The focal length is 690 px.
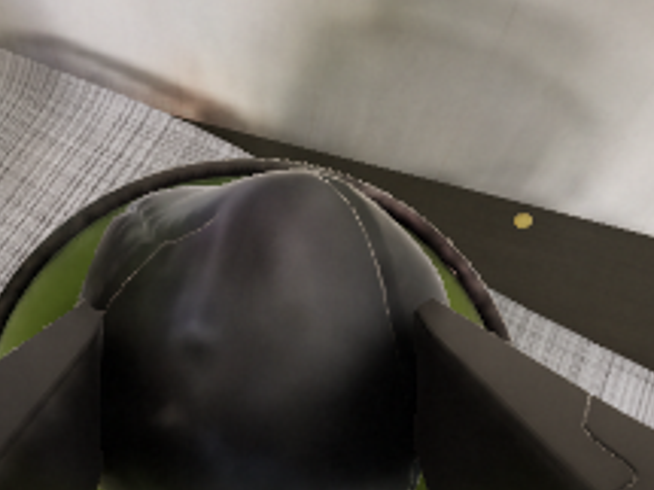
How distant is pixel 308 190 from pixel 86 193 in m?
0.17

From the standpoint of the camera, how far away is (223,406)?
7.5cm

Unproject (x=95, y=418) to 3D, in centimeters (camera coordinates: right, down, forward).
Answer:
(-2.8, 2.2, 8.1)

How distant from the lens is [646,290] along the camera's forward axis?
24.3 cm

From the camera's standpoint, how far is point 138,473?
0.08 m

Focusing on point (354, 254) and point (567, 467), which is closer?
point (567, 467)

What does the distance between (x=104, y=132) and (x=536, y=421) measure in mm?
210

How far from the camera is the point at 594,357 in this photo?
22.8cm

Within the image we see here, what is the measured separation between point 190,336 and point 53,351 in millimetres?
16

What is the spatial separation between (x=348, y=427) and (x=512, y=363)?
0.068 ft

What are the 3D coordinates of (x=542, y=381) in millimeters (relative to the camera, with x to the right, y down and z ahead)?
(24, 15, 73)

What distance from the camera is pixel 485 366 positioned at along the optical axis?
0.08m

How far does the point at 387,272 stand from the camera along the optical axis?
0.296ft

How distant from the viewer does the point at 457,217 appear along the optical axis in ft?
0.81

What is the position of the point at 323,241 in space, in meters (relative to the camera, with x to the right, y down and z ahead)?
(0.000, 0.000, 0.084)

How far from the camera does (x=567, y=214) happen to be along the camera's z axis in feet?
0.83

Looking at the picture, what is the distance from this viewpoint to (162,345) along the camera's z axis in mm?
78

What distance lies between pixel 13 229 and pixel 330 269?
0.17m
